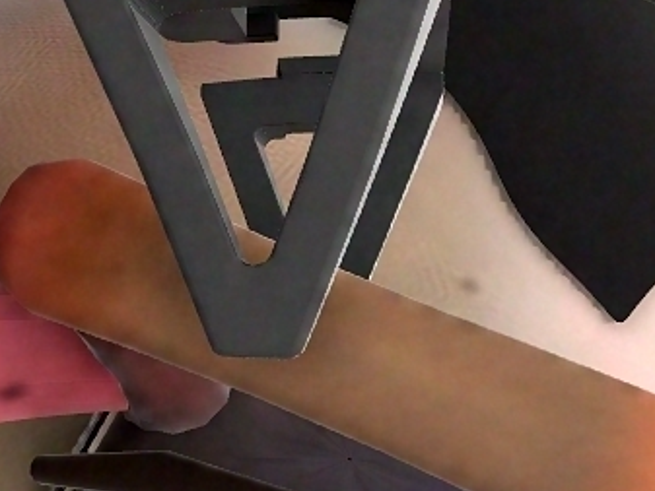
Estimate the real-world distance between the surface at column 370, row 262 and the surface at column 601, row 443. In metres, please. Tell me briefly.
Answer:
0.081 meters
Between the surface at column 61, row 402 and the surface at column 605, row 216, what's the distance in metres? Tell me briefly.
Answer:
~0.243 meters
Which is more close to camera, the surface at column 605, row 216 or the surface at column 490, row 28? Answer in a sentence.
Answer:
The surface at column 605, row 216 is closest.
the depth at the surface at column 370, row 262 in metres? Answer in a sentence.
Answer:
I'd say 0.190 meters.
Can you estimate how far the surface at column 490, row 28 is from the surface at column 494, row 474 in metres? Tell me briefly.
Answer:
Somewhere around 0.295 meters.
